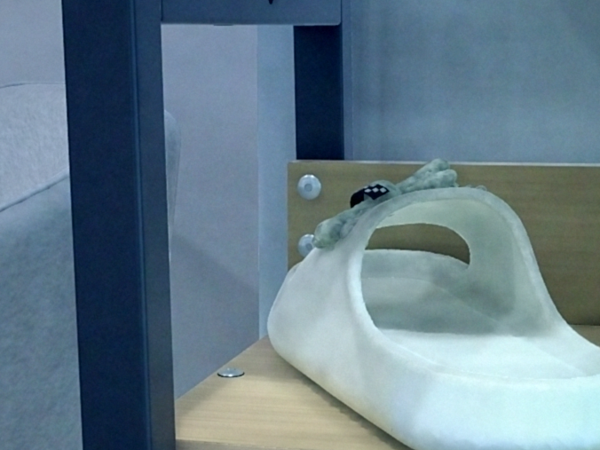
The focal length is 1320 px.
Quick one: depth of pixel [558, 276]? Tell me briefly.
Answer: 644 mm.
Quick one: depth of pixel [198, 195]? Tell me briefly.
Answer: 1494 mm.
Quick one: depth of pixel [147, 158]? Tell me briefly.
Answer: 422 mm.
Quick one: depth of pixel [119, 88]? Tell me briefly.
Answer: 413 mm.
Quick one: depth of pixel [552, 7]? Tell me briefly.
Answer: 687 mm.
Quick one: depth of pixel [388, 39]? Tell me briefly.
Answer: 712 mm.
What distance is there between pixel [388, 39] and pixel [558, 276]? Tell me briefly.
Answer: 163 mm
